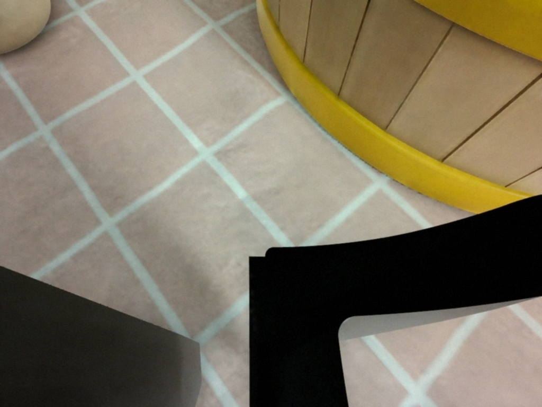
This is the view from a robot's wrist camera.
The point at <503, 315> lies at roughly 0.083m from the camera.
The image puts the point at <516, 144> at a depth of 0.067m.
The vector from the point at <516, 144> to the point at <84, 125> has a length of 0.134m.
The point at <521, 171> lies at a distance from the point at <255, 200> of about 0.073m.
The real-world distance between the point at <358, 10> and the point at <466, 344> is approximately 0.093m.
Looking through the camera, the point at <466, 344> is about 0.081m away.
